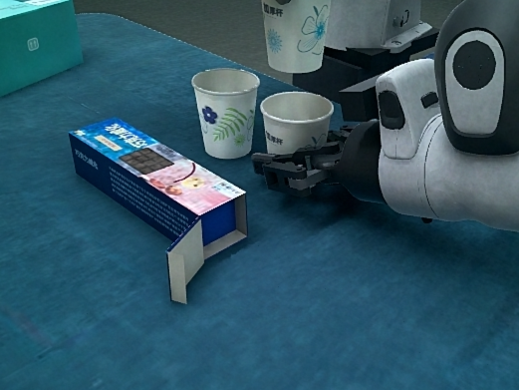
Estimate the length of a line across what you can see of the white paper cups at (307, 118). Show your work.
True span ≈ 6.5 cm
Edges: (265, 126), (330, 115)
Span in pixels = √((330 - 265)² + (126 - 115)²) = 66 px
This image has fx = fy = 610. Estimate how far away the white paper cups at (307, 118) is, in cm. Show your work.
Distance from the camera = focal length · true span / span in pixels = 610 · 6.5 / 66 = 60.1 cm
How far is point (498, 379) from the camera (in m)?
0.430
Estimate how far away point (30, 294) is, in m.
0.480
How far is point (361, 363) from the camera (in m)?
0.437
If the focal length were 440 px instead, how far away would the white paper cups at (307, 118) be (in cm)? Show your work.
Distance from the camera = focal length · true span / span in pixels = 440 · 6.5 / 66 = 43.3 cm
